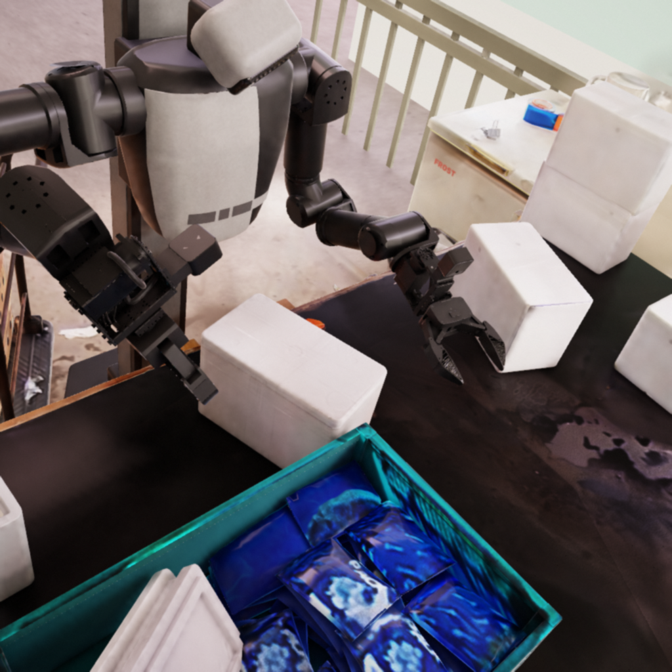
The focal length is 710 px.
Query: Looking at this photo, what's the depth of the sealed foam box at 607,161 in m? Round it. Answer in a sentence.
Result: Looking through the camera, the sealed foam box at 607,161 is about 1.7 m away.
Query: What's the length of the vector from the ice pack at 239,569 to the sealed foam box at 607,161 in m? Round it. Answer in a sentence.
Result: From the ice pack at 239,569 to the sealed foam box at 607,161 it is 1.3 m.
Query: in the picture how much farther away the tape dispenser at 542,114 is than the surface at 619,654
I need it in m. Round it. Answer in a sentence.
Result: The tape dispenser at 542,114 is more remote from the camera than the surface at 619,654 by 1.4 m.
Query: What distance is the ice pack at 239,569 from the camera at in m? Round it. Answer in a sentence.
Result: From the lens, the ice pack at 239,569 is about 1.0 m away.
Query: If you measured from the camera, how much farther would the surface at 631,82 be than the surface at 109,462 in m? Round it. Answer in a sentence.
Result: Along the optical axis, the surface at 631,82 is offset behind the surface at 109,462 by 1.1 m.
